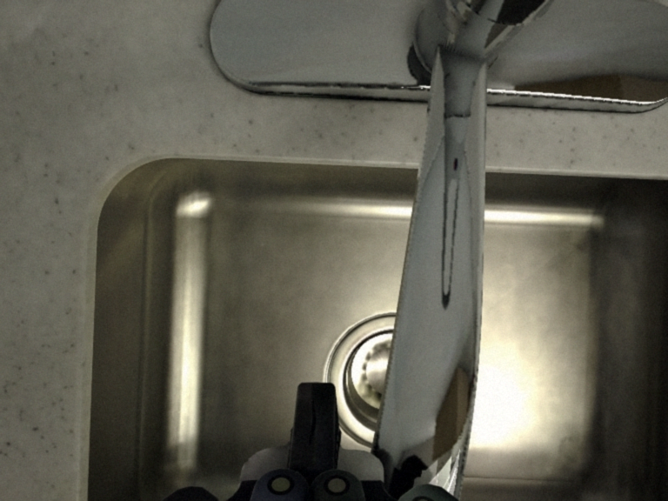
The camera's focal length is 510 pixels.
Prompt: Tell me if the faucet spout at (456, 186) is beyond 400 mm from the camera.
[A] No
[B] Yes
Response: [A]

Prompt: Does the camera see point (110, 464) from a shorter distance than point (484, 70)?
[A] No
[B] Yes
Response: [A]

Prompt: Of point (326, 356) and point (56, 103), which has the smaller depth?
[A] point (326, 356)
[B] point (56, 103)
Response: [B]

Prompt: Which sits further from the lens, point (213, 235) or point (90, 63)?
[A] point (90, 63)
[B] point (213, 235)
Response: [B]

Prompt: Is point (343, 172) at less than 300 mm from the camera?
[A] No
[B] Yes
Response: [A]

Prompt: Measure how far point (213, 235) and the faucet spout at (456, 186) are from each other.
[A] 911 mm
[B] 288 mm
[C] 512 mm
Response: [B]

Prompt: Point (56, 103) is how far from point (90, 63)?
[A] 28 mm
[B] 17 mm
Response: [A]

